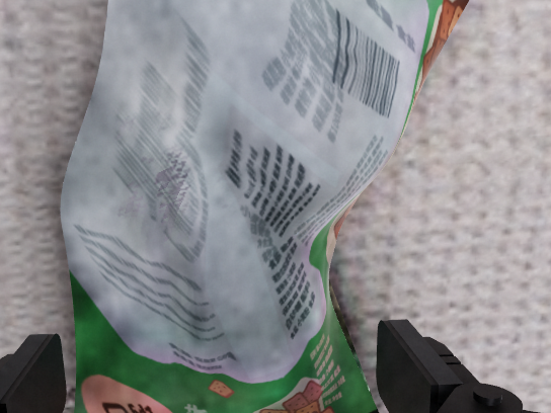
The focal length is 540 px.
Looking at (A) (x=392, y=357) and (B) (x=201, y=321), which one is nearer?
(A) (x=392, y=357)

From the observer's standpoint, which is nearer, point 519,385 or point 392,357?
point 392,357

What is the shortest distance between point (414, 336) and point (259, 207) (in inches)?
2.06

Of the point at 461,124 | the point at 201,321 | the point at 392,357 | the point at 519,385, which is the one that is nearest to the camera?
the point at 392,357

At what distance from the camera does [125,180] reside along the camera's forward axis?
6.09 inches

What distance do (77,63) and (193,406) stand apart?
11.6 centimetres

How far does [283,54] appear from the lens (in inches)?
5.84

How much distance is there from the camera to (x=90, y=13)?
168mm

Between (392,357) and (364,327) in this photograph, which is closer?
(392,357)

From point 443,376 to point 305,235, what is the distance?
62 mm

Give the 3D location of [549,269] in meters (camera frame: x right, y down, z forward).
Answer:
(0.106, 0.025, 0.219)

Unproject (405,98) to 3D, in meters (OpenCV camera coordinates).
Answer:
(0.038, -0.032, 0.166)

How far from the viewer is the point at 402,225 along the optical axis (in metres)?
0.203

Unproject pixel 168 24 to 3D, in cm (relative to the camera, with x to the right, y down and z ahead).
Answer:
(-2.9, -4.9, 14.8)

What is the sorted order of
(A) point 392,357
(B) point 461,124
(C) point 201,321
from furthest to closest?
(B) point 461,124 > (C) point 201,321 > (A) point 392,357

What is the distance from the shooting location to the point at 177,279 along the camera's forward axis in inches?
6.08

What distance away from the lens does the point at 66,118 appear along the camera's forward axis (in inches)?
6.78

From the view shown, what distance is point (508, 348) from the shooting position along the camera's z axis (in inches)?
8.75

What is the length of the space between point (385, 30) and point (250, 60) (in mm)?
43

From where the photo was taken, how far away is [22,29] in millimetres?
165

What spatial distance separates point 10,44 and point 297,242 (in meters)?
0.108

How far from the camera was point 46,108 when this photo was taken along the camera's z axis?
6.71 inches

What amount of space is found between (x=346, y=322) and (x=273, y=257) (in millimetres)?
61
